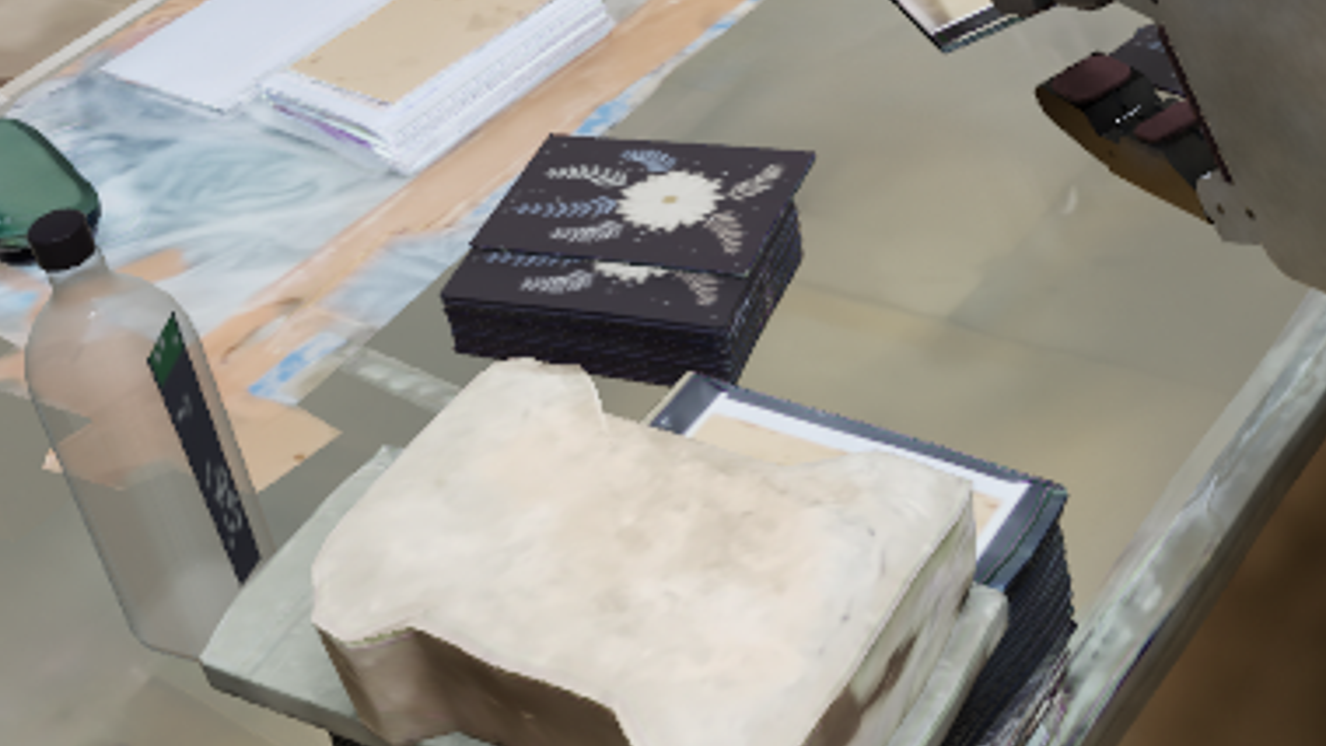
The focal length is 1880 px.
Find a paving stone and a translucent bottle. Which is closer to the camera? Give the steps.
Paving stone: pixel (519, 607), depth ≈ 61.6 cm
Translucent bottle: pixel (141, 488), depth ≈ 86.7 cm
Comparison: 61.6 < 86.7
Answer: paving stone
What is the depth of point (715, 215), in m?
1.066
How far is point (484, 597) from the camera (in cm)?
62.3
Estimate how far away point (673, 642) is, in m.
0.585
